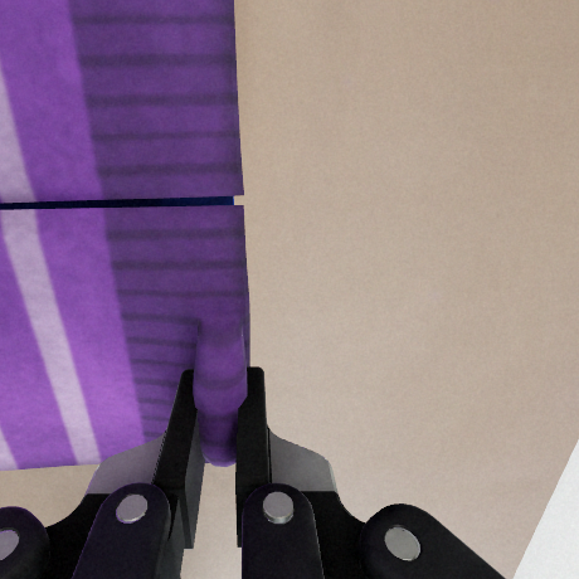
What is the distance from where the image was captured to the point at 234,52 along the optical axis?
8.5 centimetres

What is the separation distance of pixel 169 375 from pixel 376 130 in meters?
0.159

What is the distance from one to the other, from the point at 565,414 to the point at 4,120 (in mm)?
368

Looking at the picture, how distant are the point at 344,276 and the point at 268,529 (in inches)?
6.94

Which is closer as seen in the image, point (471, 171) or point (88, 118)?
point (88, 118)

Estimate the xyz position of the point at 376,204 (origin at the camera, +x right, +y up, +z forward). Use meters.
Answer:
(0.045, 0.043, 0.213)

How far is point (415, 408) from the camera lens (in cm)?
27.2

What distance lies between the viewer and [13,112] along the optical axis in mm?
79

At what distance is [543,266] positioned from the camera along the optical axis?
248mm

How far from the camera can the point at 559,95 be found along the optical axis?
212mm

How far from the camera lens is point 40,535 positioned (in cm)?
5.3

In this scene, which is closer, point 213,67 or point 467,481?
point 213,67

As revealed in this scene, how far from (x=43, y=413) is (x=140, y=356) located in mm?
38

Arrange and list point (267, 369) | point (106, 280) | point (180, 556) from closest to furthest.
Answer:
1. point (180, 556)
2. point (106, 280)
3. point (267, 369)

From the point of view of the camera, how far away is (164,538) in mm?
56

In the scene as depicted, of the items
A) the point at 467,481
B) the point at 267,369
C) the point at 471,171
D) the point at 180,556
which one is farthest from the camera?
the point at 467,481

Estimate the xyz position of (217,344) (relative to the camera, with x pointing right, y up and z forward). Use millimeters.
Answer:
(-17, -13, 86)

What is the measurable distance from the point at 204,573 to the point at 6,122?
0.352 metres

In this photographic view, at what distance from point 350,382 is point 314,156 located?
0.141 metres

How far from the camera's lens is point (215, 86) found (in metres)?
0.085

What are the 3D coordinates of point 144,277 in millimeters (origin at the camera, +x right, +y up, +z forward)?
(-36, 3, 91)

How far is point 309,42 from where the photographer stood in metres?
0.180

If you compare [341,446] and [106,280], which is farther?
[341,446]
